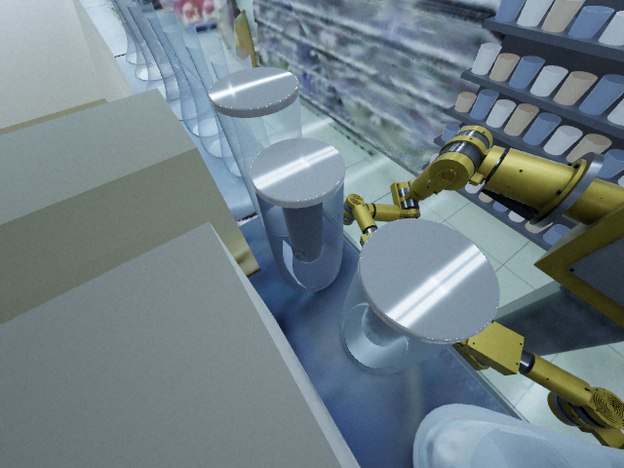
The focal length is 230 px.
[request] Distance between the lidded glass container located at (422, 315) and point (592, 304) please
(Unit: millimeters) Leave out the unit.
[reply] 687
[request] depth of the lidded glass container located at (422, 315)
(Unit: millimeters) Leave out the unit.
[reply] 140
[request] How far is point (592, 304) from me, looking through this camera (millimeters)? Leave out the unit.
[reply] 520
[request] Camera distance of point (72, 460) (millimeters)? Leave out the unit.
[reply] 88
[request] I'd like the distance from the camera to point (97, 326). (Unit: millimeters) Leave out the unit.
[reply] 116
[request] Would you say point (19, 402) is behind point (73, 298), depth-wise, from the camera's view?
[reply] No
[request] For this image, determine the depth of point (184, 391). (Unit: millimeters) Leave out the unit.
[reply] 99
